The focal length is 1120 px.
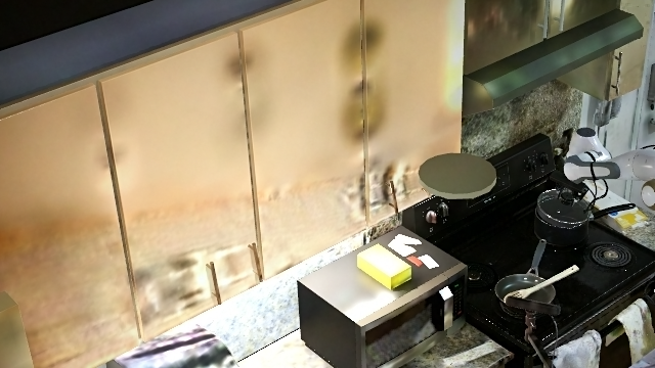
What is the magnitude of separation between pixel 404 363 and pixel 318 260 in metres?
0.472

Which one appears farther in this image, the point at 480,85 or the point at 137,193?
the point at 480,85

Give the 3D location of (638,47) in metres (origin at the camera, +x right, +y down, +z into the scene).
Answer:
(1.146, -0.504, 4.113)

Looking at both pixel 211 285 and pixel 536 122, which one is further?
pixel 536 122

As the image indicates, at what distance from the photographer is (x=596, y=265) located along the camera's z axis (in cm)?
417.1

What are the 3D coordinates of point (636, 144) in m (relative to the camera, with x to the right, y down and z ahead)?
(1.409, -0.180, 5.092)

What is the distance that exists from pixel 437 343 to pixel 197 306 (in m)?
1.085

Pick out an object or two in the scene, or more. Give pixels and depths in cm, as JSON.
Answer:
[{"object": "black microwave", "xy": [373, 338], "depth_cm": 363.1}, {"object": "pot", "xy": [581, 231], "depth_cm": 424.4}, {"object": "stove burner coil", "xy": [611, 258], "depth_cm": 419.1}, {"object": "yellow box", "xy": [388, 269], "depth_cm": 372.7}]

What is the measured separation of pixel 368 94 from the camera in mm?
3277

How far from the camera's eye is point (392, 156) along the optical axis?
345.8cm

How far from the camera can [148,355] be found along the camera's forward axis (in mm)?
3405

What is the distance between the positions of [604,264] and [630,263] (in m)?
0.105

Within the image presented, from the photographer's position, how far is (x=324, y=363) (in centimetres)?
385.4

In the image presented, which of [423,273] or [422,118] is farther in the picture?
[423,273]

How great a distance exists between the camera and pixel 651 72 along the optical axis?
492.6 centimetres

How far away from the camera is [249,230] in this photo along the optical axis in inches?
125.33

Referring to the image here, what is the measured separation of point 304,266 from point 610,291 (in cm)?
111.5

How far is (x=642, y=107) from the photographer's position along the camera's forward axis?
499.6 cm
